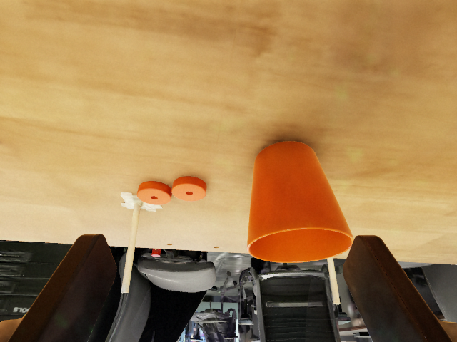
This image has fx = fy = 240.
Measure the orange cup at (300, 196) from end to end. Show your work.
Real size ~ 10.3 cm
Edges: (300, 142), (300, 262)
Size in pixels = 262 - 142 = 120 px
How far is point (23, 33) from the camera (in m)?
0.139
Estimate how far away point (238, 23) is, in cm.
13.5
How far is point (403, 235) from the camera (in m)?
0.385
